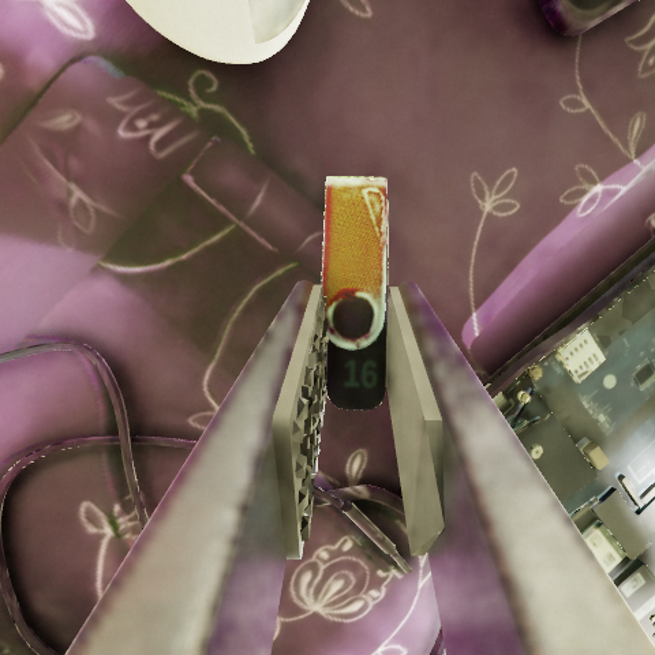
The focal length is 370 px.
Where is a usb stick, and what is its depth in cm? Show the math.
Location: (360, 337)
Opposite edges: (352, 409), (356, 176)
Span in the image = √((356 − 352)² + (409 − 176)²) = 233 px
Real span ≈ 6.0 cm
Distance = focal length × real span ÷ span in the image = 370 × 6.0 ÷ 233 = 9.5 cm
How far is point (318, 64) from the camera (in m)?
0.14
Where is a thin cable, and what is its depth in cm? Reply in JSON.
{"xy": [38, 650], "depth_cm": 14.2}
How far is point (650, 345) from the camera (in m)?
0.16
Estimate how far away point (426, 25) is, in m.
0.14
